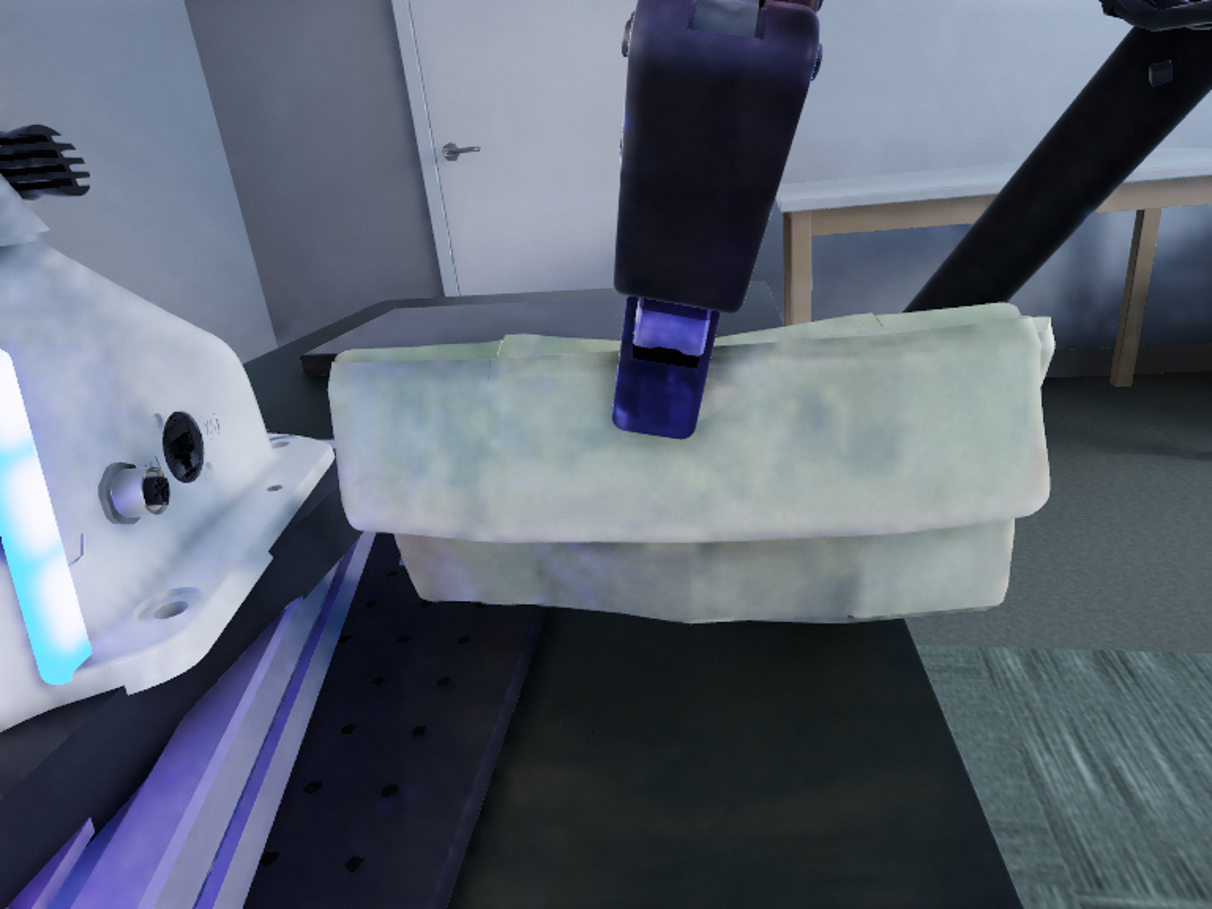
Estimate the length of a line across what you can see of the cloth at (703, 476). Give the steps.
Physical size ≈ 19.4 cm
Edges: (342, 500), (1047, 454)
Size in the image = √((1047 − 342)² + (500 − 454)²) = 706 px
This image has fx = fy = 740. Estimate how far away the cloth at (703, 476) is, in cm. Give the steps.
Depth = focal length × physical size / size in the image = 740 × 19.4 / 706 = 20.3 cm
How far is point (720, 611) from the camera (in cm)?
25.6
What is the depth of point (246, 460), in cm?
28.4
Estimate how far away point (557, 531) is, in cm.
20.6
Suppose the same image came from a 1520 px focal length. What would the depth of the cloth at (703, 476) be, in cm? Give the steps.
Depth = focal length × physical size / size in the image = 1520 × 19.4 / 706 = 41.8 cm
